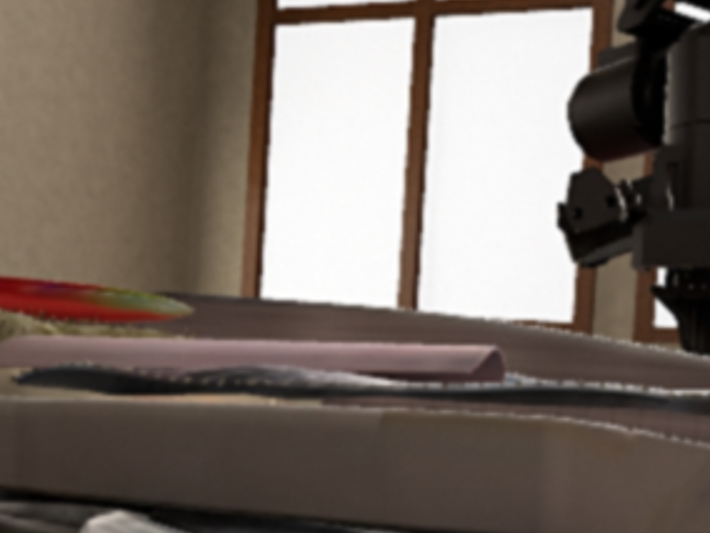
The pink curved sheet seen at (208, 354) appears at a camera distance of 19 centimeters.
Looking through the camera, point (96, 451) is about 16 centimeters away.
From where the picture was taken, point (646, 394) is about 14 centimeters away.
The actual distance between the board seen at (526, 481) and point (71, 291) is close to 23 centimeters.
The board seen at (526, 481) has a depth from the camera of 12 centimeters.
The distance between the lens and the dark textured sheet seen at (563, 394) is 15 centimeters.
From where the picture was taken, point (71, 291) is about 33 centimeters away.
